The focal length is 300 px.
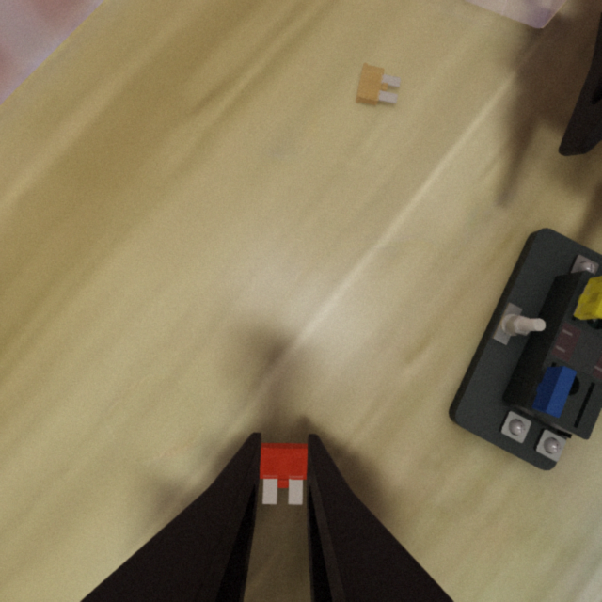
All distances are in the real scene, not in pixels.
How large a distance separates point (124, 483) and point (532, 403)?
170 mm

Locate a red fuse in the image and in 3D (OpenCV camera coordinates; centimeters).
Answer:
[293, 462], at (-0.3, 5.5, 10.1)

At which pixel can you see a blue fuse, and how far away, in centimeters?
(560, 380), 10.5 centimeters

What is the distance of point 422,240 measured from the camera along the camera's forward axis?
14.0 centimetres

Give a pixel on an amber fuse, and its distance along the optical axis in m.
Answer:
(369,87), 0.142 m

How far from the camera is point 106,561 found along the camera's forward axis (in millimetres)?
124

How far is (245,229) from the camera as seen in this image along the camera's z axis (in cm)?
13.8

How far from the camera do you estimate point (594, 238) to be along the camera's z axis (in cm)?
14.2

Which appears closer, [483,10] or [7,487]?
[7,487]

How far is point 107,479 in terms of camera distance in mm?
127

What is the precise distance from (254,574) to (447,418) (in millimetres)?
106

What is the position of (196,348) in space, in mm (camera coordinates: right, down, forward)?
(-47, 21, 132)

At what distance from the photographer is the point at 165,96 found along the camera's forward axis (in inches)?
5.61

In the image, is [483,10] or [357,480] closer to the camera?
[357,480]

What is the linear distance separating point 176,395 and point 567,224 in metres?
0.20

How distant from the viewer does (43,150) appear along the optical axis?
0.14 metres

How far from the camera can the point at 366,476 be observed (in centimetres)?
13.0

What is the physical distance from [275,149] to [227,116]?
28 millimetres

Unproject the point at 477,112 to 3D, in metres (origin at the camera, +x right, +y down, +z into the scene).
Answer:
(0.087, -0.093, 0.146)

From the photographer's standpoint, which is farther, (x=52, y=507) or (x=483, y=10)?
(x=483, y=10)
